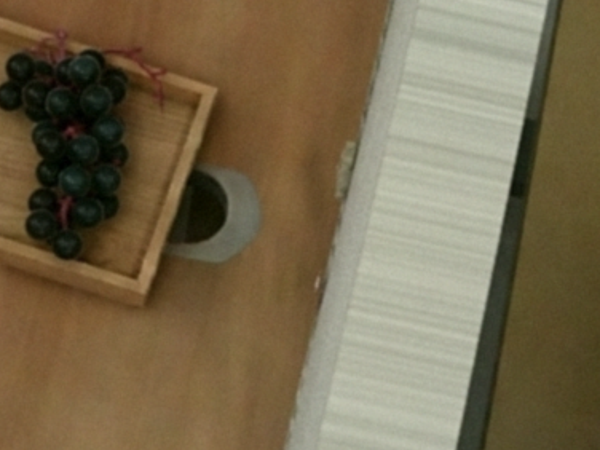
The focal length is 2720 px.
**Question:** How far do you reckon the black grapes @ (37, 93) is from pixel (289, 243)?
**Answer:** In the real scene, the black grapes @ (37, 93) and pixel (289, 243) are separated by 0.6 ft, point to point.

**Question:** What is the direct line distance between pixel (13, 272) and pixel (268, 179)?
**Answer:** The distance separating pixel (13, 272) and pixel (268, 179) is roughly 0.6 ft.

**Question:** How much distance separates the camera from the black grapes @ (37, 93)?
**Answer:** Relative to the camera, the black grapes @ (37, 93) sit at a depth of 5.8 ft.

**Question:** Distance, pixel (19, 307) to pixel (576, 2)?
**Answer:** The direct distance between pixel (19, 307) and pixel (576, 2) works out to 1.5 ft.

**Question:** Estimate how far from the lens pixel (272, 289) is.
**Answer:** Along the camera's viewing axis, pixel (272, 289) is 5.9 ft out.

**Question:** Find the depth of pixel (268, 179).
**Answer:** The camera is separated from pixel (268, 179) by 6.0 ft.

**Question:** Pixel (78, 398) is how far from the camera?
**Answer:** The camera's distance to pixel (78, 398) comes out to 5.7 ft.

